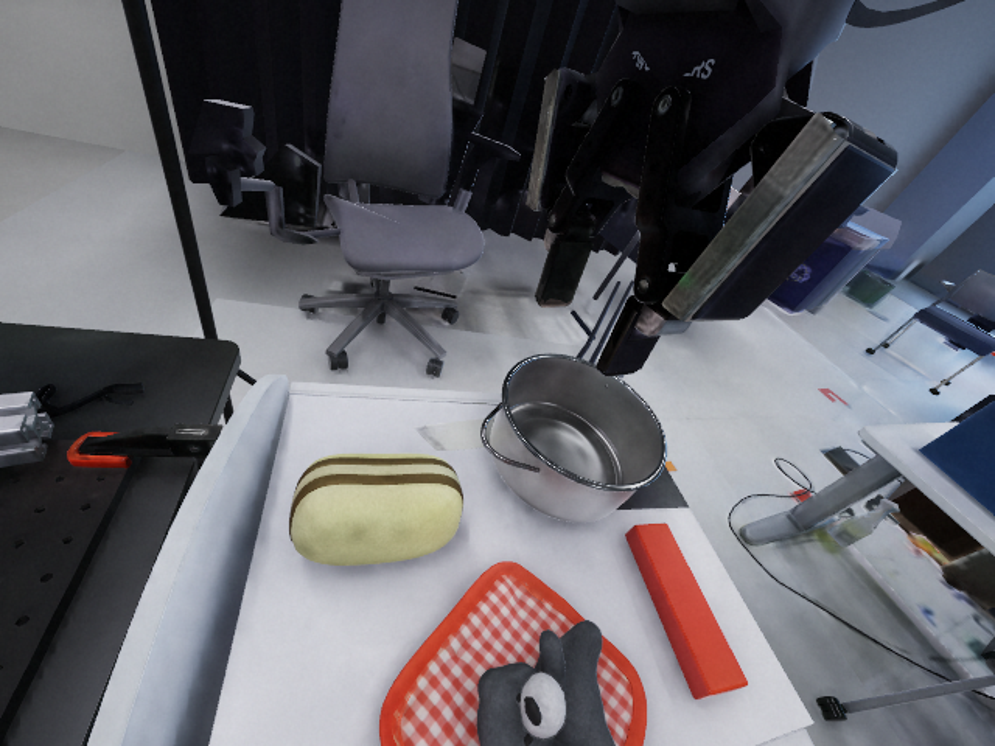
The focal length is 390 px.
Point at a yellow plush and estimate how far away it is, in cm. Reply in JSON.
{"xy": [339, 524], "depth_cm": 17.8}
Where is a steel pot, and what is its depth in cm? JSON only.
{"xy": [610, 442], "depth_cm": 33.1}
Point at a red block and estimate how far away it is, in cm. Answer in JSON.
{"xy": [673, 610], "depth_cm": 22.7}
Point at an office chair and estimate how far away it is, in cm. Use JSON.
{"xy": [380, 87], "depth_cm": 132.9}
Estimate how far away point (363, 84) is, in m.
1.32
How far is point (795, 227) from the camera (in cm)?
10.5
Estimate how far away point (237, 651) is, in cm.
17.1
